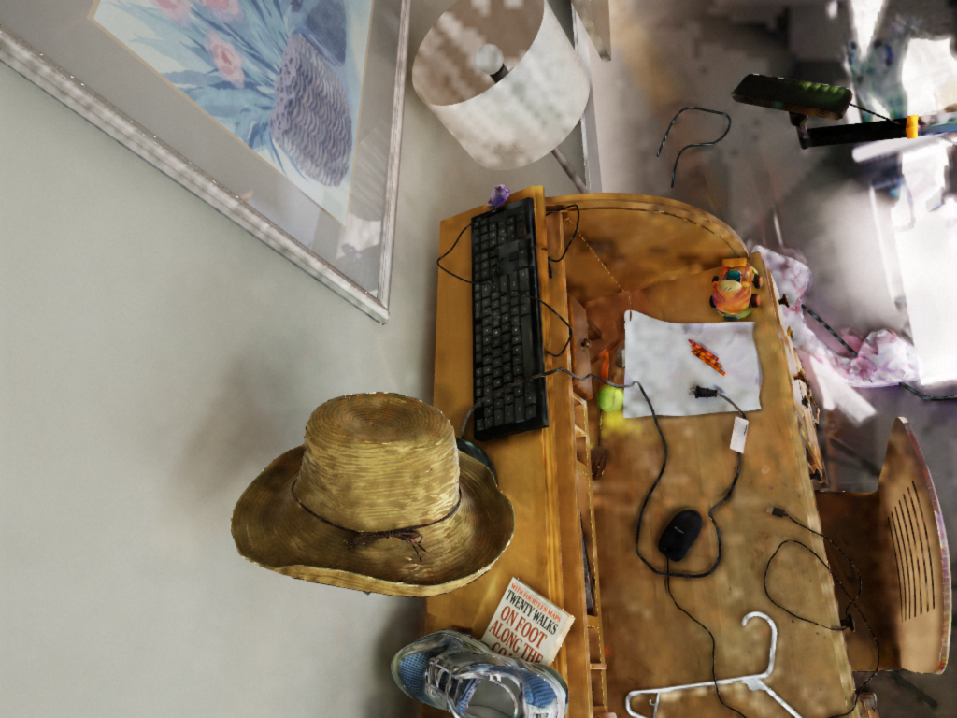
Edge to edge, the straw hat at pixel x=309, y=511 spans about 312 mm.
The photo places the book at a depth of 927 mm.
Looking at the straw hat at pixel x=309, y=511 and the white hanger at pixel x=751, y=680, the one further back is the white hanger.
The black keyboard at pixel x=498, y=366 and the white paper sheet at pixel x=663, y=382 differ in depth, and the closer of them is the black keyboard.
